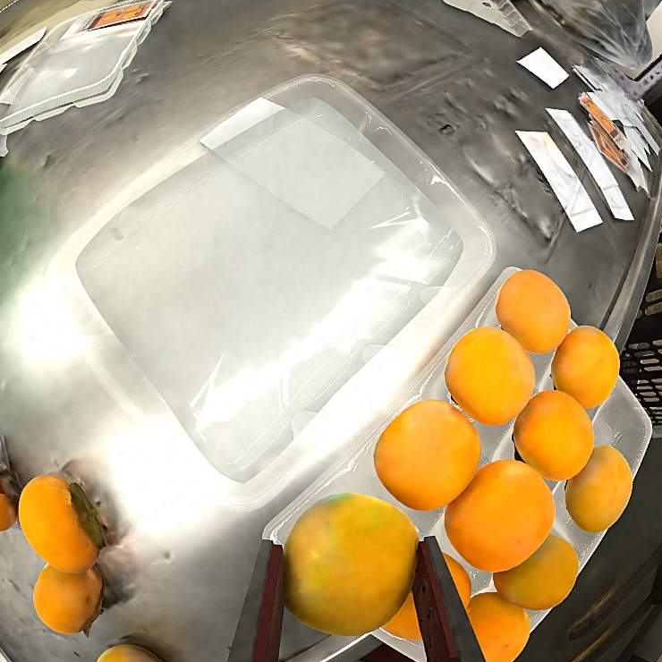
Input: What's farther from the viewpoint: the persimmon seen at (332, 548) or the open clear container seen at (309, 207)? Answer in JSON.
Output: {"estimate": "open clear container"}
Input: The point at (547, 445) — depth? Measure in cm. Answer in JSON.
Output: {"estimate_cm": 12.7}
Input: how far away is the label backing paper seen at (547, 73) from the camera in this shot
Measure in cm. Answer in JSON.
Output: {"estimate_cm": 29.2}
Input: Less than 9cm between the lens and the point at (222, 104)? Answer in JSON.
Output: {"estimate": false}
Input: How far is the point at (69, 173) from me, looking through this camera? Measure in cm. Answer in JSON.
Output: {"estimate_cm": 16.9}
